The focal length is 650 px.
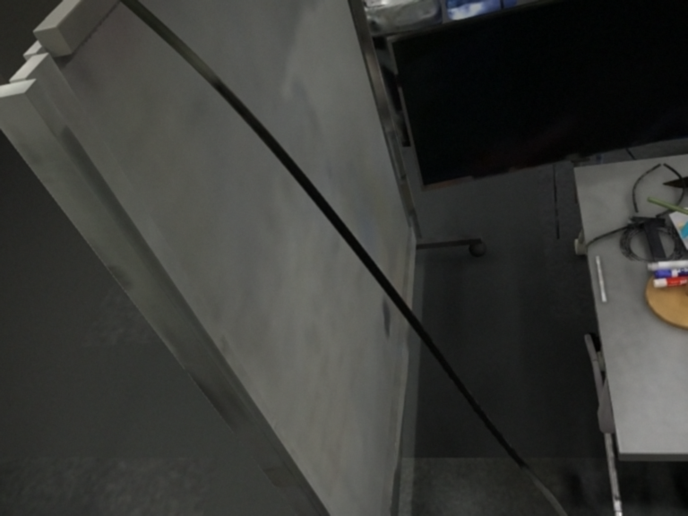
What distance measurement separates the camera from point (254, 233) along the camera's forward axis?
108.1cm

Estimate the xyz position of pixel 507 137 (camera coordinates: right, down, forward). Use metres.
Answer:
(0.335, -0.247, 1.325)

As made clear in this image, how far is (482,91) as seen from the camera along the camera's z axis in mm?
1243

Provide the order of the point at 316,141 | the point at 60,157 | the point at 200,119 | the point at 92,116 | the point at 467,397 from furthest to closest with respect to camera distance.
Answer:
the point at 316,141, the point at 200,119, the point at 467,397, the point at 92,116, the point at 60,157

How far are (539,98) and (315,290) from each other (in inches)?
23.13

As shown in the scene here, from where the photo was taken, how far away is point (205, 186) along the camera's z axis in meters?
0.930

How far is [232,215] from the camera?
39.60 inches

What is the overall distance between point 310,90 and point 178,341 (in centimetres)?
79.5

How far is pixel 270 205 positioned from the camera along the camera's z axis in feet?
3.790

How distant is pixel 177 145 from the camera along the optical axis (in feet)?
2.840

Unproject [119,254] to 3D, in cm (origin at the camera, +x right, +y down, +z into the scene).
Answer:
(-24.3, -0.3, 70.2)

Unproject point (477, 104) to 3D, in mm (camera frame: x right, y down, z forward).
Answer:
(262, -300, 1264)

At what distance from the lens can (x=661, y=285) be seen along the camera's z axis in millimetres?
1260

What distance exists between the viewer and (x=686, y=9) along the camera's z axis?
3.716 ft

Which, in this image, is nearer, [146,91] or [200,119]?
[146,91]

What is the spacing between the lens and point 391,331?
1999 millimetres

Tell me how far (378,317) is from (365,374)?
23.6 cm

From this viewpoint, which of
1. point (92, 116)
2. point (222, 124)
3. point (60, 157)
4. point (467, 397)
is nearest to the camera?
point (60, 157)

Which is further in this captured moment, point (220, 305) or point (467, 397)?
point (220, 305)

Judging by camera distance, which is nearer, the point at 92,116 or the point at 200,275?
the point at 92,116

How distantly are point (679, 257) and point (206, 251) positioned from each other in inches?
38.27

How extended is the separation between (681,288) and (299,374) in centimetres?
75.6

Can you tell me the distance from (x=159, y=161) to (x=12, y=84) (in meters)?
0.252
